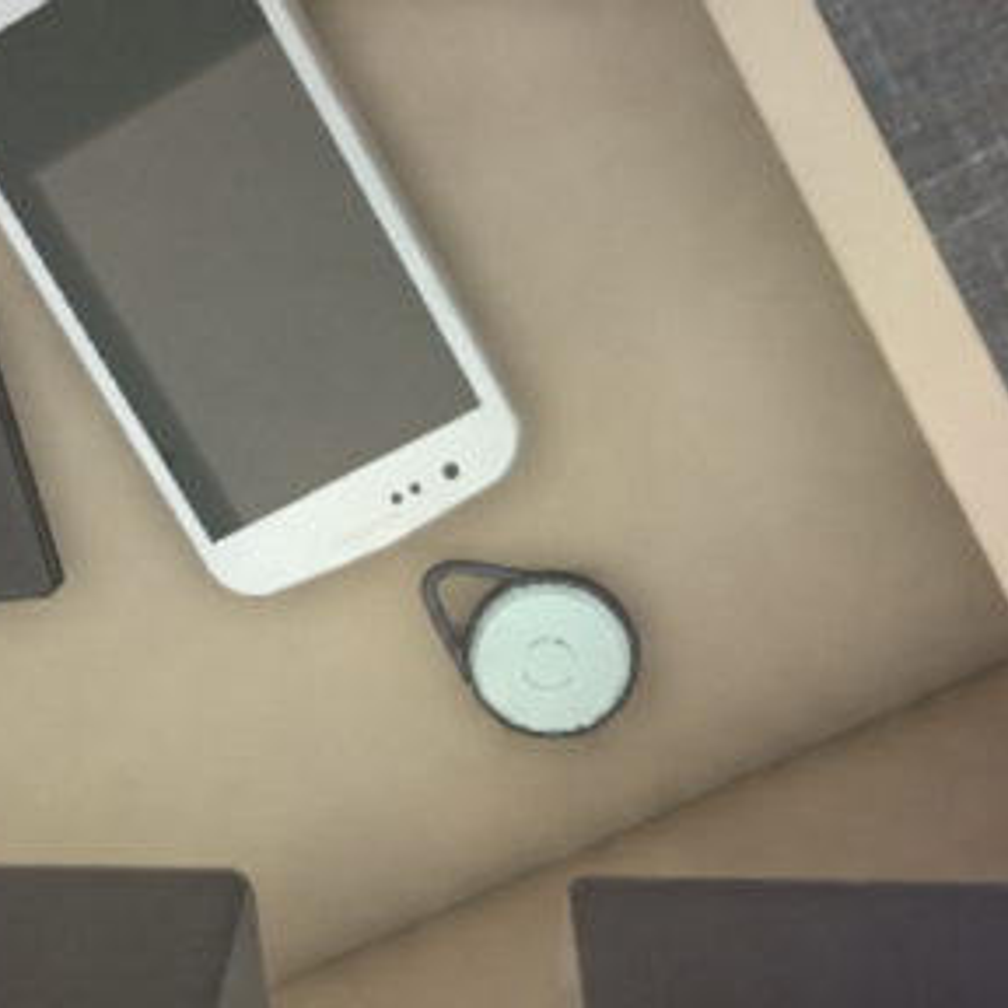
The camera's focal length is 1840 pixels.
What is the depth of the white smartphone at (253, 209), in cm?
34.1
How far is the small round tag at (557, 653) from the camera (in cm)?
35.0
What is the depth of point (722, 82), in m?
0.316
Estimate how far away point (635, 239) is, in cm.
32.6
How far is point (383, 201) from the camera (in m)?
0.321
